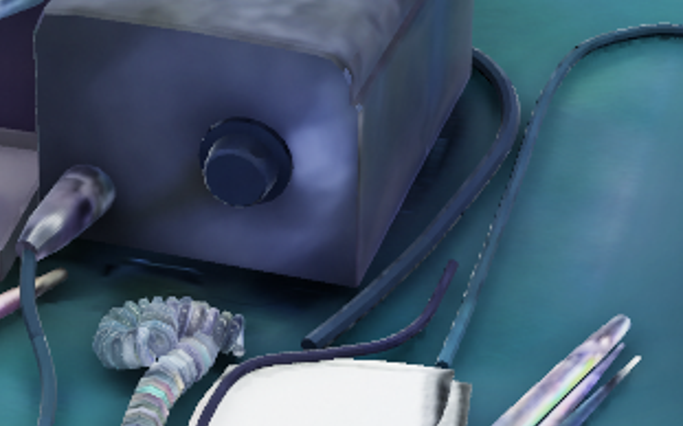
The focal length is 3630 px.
<question>What's the as-the-crow-flies distance from the black control box at (211,34) to pixel (435,220)? Give it in m. No need to be exact.</question>
<answer>0.1</answer>
<question>What distance separates pixel (319,176) from pixel (77,402)? Give it in m. No need to be exact.</question>
<answer>0.1</answer>
<question>Depth reading at the black control box at (211,34)? Give it in m. No need to be exact.</question>
<answer>1.2</answer>
<question>So how far away from us is pixel (591,214) in this picture? Give it in m. No need to be exact.</question>
<answer>1.3</answer>
<question>Can you tell how far pixel (23,209) is from the camera? Give it in m. No need to be exact.</question>
<answer>1.2</answer>
<question>At what distance from the camera does pixel (435,220) appear? Give it in m. No need to be exact.</question>
<answer>1.3</answer>
